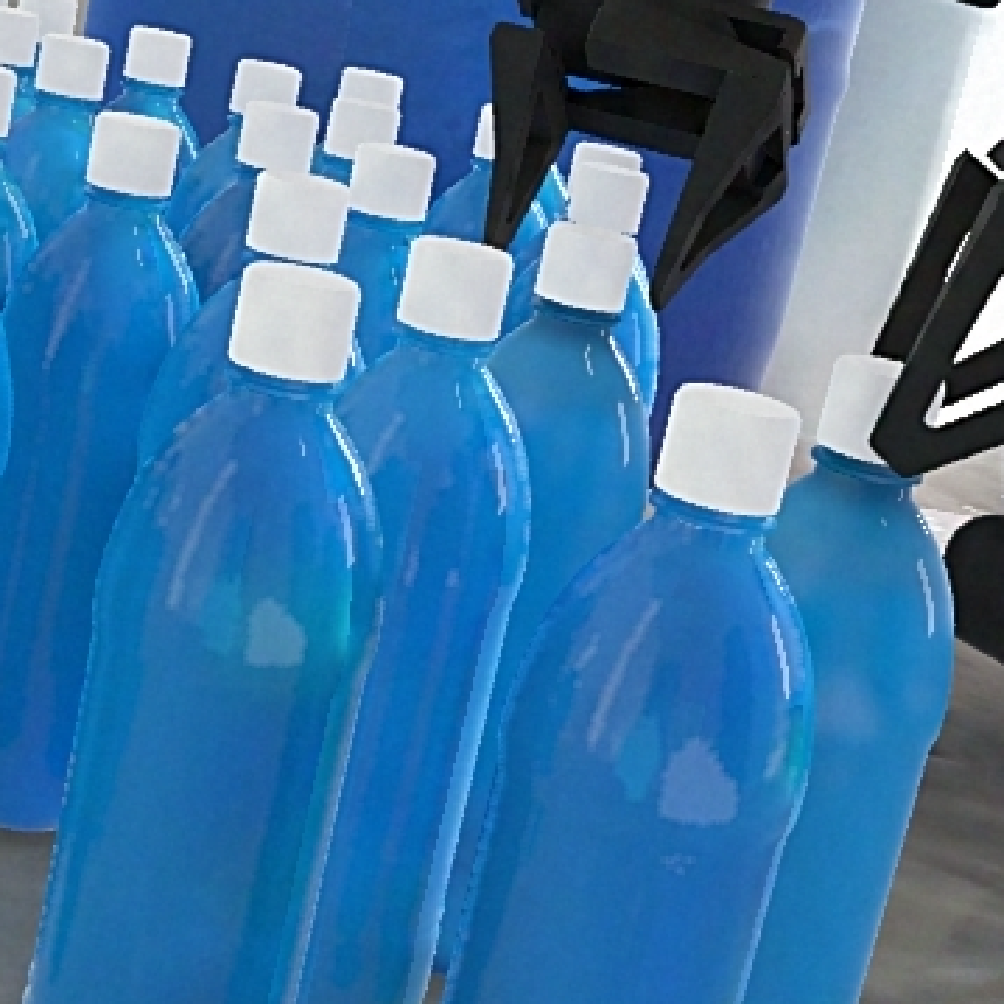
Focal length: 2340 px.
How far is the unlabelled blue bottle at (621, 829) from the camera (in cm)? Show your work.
Actual size ≈ 7.2 cm
Opposite edges: (487, 800), (777, 864)
Apparent size = √((777 - 487)² + (864 - 800)²) = 297 px
Depth = focal length · actual size / apparent size = 2340 · 7.2 / 297 = 56.7 cm
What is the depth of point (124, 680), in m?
0.604
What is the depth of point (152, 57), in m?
1.166
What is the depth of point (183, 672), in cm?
59.3
